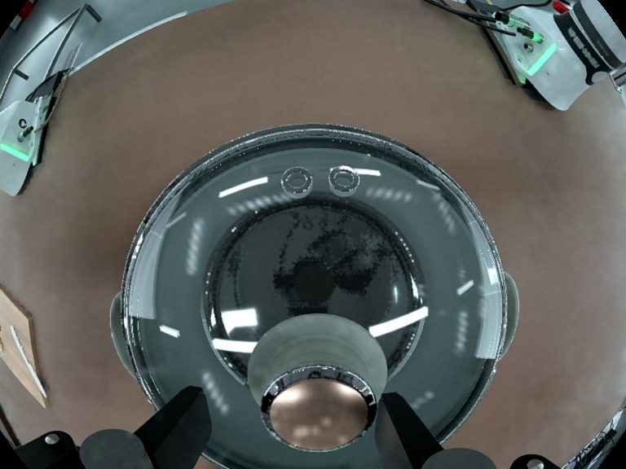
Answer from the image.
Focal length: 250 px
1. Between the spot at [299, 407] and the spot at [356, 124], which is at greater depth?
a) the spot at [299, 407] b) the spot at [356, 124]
b
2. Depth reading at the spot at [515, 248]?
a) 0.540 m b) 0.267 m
b
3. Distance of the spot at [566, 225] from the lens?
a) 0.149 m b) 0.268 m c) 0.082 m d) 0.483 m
b
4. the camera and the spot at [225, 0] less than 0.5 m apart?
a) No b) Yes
a
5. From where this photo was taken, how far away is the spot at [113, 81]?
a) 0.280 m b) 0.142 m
a
